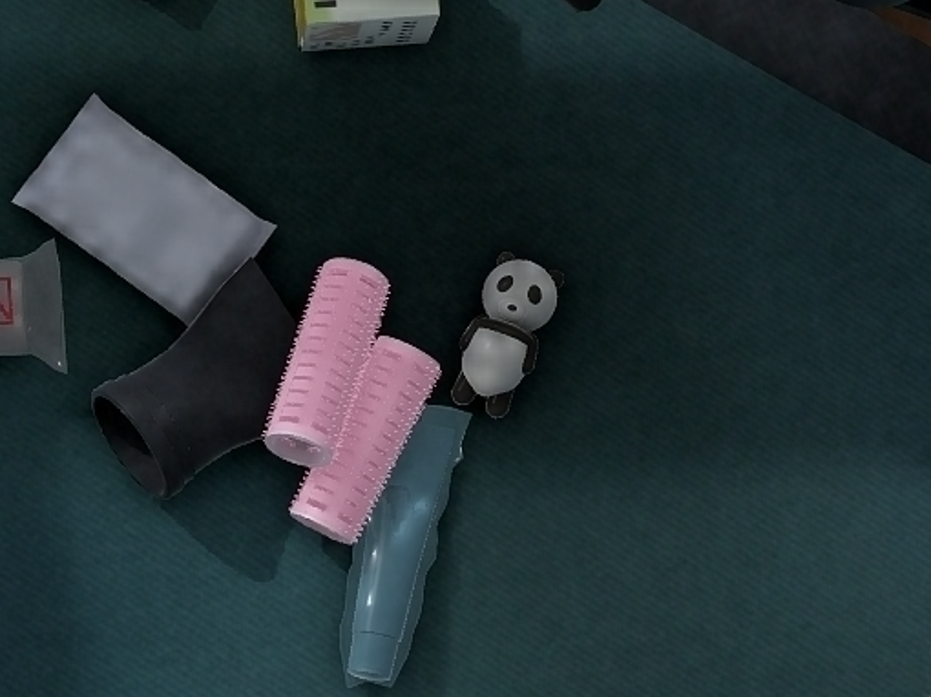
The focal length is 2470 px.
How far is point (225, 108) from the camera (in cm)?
97.9
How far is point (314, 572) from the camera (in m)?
0.971
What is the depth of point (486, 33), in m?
0.996
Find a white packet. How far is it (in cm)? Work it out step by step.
Position in the image: (172, 216)
Opposite edges: (107, 264), (182, 161)
Apparent size = √((182 - 107)² + (264 - 161)²) = 127 px
Real size ≈ 5.0 cm
Distance = focal length × real size / apparent size = 2470 × 5.0 / 127 = 97.2 cm
